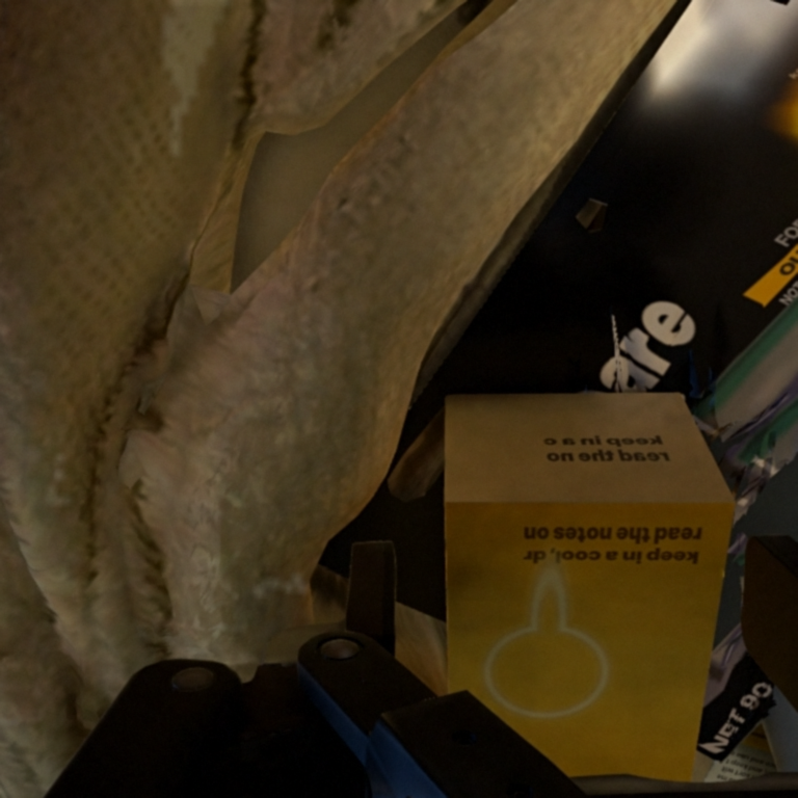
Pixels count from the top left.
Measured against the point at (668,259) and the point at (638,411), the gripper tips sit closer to the point at (638,411).
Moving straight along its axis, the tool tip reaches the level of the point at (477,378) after 0.023 m.
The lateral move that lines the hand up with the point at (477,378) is 0.014 m to the left.
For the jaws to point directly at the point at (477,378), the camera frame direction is up.
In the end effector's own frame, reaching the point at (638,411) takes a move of 0.017 m to the right, 0.029 m up and 0.014 m forward.
